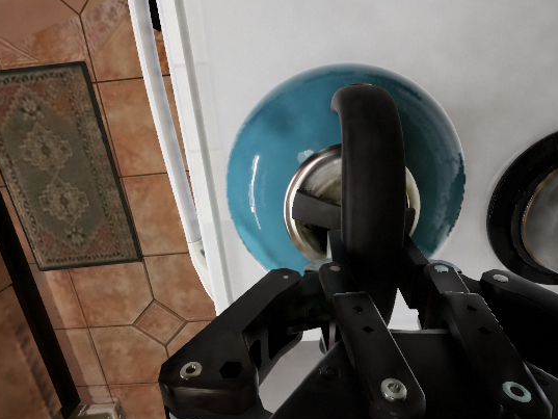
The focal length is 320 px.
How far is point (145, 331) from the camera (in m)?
1.50
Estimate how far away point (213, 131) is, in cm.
34.1
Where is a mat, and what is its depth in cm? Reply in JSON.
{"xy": [61, 126], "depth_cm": 120.5}
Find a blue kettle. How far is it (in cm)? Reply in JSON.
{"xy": [387, 116], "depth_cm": 14.8}
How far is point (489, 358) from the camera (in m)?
0.07
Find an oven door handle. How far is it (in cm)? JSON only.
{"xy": [155, 86], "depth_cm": 38.8}
